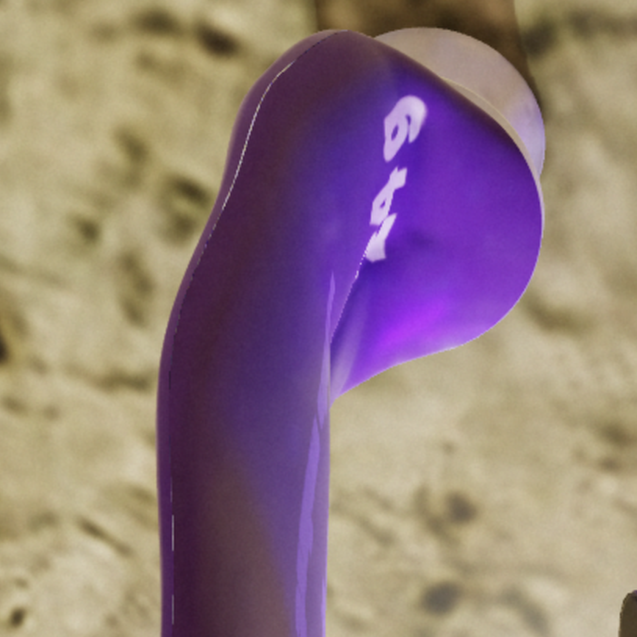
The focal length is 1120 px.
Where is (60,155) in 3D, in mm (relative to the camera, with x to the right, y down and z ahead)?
(-38, -24, 161)

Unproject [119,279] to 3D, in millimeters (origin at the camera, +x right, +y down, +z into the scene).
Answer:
(-30, -6, 168)

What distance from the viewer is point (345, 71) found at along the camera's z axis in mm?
93

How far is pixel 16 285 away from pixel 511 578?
3.45 inches

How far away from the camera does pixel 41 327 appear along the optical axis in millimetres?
175

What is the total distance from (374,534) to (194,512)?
13.2 cm

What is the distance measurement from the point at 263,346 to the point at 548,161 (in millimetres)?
89

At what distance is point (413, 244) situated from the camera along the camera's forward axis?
11.4 cm

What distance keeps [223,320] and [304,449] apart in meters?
0.01

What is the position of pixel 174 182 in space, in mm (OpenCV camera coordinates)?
(-21, -19, 159)

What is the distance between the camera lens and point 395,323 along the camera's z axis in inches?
4.64

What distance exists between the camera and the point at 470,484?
17.0 centimetres

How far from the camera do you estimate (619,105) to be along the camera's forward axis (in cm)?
14.0

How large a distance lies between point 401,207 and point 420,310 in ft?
0.04

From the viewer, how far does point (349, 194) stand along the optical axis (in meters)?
0.09

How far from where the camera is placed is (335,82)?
90 mm

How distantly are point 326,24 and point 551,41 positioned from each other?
0.094 feet

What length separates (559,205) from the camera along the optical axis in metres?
0.15
